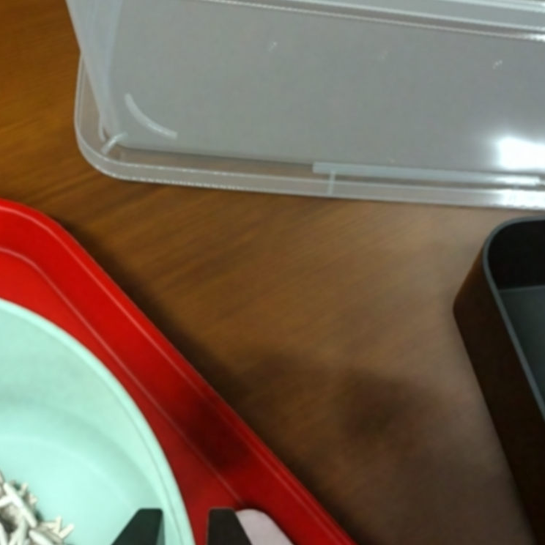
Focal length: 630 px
**what's the forward distance to the clear plastic container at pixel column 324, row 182 from the fingertips along the tool axis
Tell me briefly.**
0.194 m in the pointing direction.

**Which direction, up or down in its own view, must the hand go to point right at the clear plastic container? Tell me briefly.**
In the picture, up.

**how far sideways is the clear plastic container from the tool tip
Tell me briefly.**
Approximately 0.051 m right.

